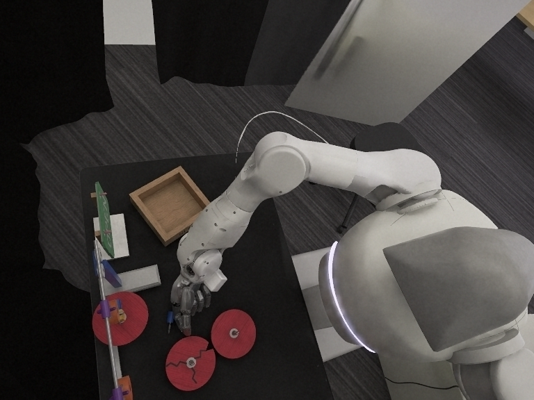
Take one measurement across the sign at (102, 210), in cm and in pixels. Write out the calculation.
Actual size ≈ 17.1 cm
Edge pixels: (100, 186), (108, 254)
Apparent size = √((108 - 100)² + (254 - 186)²) = 68 px
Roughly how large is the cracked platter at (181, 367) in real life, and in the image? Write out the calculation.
Actual size ≈ 12.2 cm
Edge pixels: (166, 363), (215, 363)
Apparent size = 215 - 166 = 49 px
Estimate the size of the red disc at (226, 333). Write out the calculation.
Actual size ≈ 12.4 cm
Edge pixels: (210, 333), (255, 333)
Apparent size = 255 - 210 = 45 px
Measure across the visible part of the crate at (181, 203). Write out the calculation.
Actual size ≈ 18.3 cm
Edge pixels: (146, 222), (195, 184)
Apparent size = √((195 - 146)² + (222 - 184)²) = 62 px
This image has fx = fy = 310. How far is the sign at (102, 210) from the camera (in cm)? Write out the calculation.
Depth = focal length · actual size / apparent size = 310 · 17.1 / 68 = 78.0 cm
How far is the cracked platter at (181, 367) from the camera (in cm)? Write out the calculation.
Depth = focal length · actual size / apparent size = 310 · 12.2 / 49 = 77.2 cm
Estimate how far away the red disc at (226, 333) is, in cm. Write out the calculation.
Depth = focal length · actual size / apparent size = 310 · 12.4 / 45 = 85.4 cm
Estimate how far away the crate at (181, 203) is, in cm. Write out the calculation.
Depth = focal length · actual size / apparent size = 310 · 18.3 / 62 = 91.5 cm
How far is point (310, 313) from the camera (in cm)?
113.0
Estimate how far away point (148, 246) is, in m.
0.918
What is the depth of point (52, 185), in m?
1.612
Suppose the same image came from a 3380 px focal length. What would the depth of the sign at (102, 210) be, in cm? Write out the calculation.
Depth = focal length · actual size / apparent size = 3380 · 17.1 / 68 = 850.0 cm
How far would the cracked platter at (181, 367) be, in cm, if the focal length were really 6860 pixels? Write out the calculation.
Depth = focal length · actual size / apparent size = 6860 · 12.2 / 49 = 1708.0 cm
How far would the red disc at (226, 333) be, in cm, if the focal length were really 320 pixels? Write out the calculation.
Depth = focal length · actual size / apparent size = 320 · 12.4 / 45 = 88.2 cm
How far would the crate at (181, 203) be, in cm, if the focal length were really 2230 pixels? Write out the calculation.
Depth = focal length · actual size / apparent size = 2230 · 18.3 / 62 = 658.2 cm
